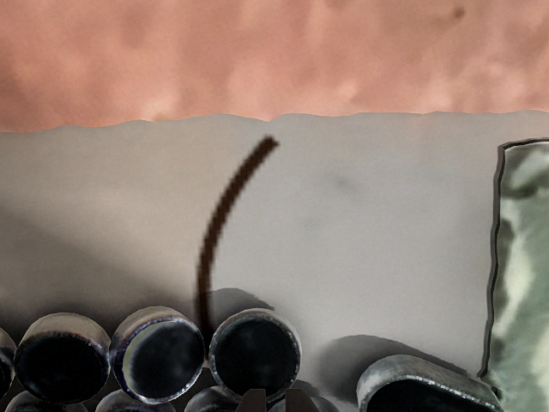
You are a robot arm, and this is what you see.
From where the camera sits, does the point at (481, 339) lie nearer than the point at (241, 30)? No.
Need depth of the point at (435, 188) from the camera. It's about 4.6 in away.
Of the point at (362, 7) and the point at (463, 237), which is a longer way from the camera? It's the point at (463, 237).
